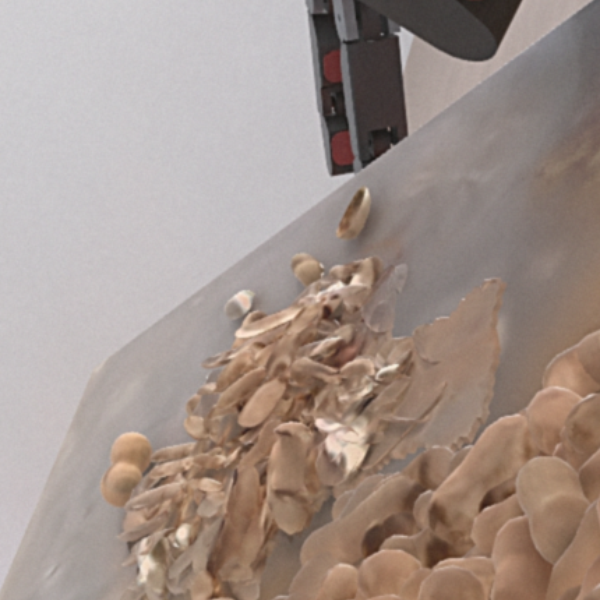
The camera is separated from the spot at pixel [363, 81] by 99 centimeters.
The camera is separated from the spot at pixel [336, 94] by 114 centimeters.
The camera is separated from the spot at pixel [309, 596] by 36 centimeters.
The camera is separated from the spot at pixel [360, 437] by 39 centimeters.
